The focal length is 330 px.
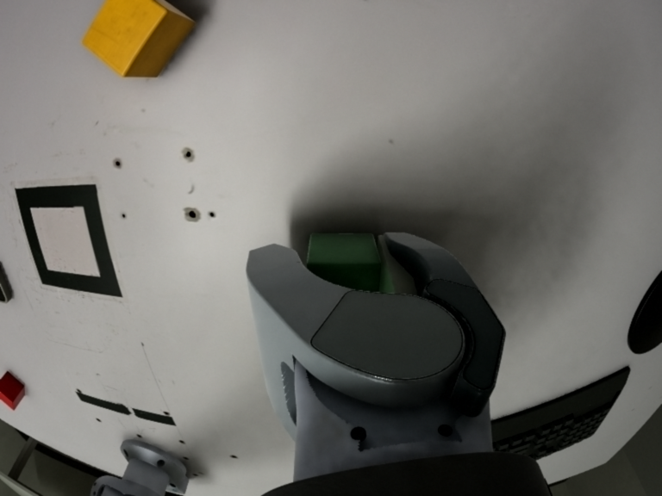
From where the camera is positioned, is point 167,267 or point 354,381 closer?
point 354,381

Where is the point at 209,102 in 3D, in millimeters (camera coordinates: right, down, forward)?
(-72, -86, 171)

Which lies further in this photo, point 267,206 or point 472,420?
point 267,206

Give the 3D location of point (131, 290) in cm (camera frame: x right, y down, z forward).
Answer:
(-16.2, 3.5, 23.1)

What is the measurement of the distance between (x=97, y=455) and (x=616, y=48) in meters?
0.854

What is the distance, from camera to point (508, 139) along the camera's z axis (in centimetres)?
17.9

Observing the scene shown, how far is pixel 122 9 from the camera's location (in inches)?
4.32

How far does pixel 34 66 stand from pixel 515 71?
1.115 ft

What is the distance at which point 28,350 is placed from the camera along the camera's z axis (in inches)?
10.97

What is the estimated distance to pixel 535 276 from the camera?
22.5 centimetres

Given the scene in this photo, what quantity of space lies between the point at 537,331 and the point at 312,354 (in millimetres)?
257

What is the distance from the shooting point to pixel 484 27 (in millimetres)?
148

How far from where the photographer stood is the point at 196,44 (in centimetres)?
15.4

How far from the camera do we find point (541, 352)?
265mm

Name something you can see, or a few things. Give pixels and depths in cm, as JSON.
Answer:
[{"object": "yellow cube", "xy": [136, 26], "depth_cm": 11.5}, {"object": "red cube", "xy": [9, 384], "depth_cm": 29.8}, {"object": "keyboard", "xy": [568, 430], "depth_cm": 33.1}]

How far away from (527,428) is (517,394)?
0.247 feet

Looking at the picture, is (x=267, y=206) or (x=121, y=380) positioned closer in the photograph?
(x=267, y=206)

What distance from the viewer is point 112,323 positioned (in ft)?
0.812
